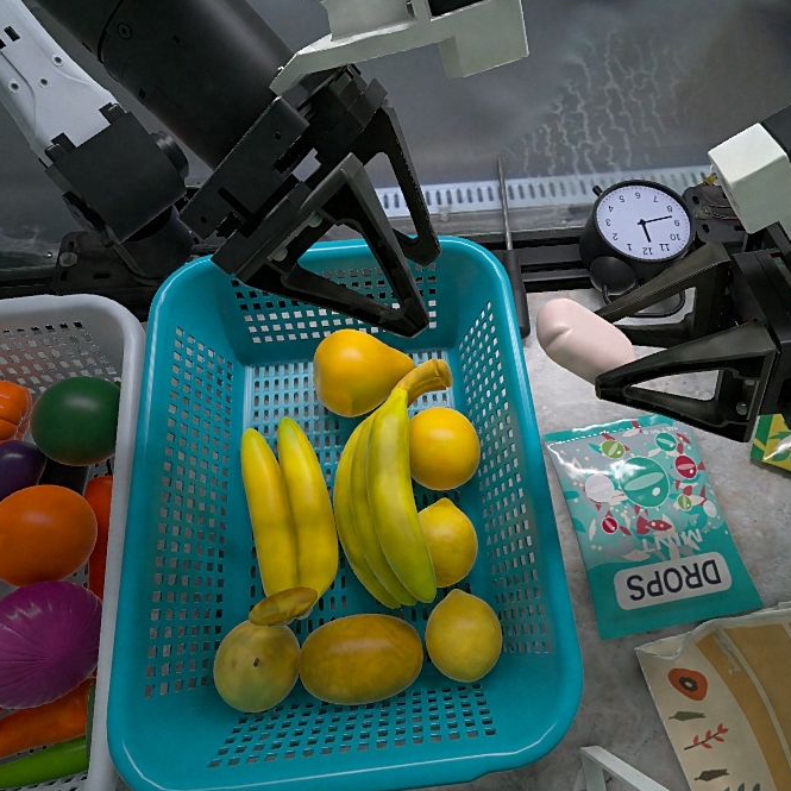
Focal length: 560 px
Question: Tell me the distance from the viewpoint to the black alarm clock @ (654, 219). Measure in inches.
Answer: 20.5 in

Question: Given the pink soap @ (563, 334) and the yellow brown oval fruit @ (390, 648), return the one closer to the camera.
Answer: the pink soap

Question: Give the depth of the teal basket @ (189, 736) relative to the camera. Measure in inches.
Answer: 13.3 in

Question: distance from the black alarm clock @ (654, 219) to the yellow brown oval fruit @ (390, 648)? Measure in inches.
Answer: 16.9 in

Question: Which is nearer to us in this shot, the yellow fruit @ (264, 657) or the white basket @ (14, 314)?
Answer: the yellow fruit

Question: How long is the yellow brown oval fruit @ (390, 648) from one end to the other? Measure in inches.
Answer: 3.2 in

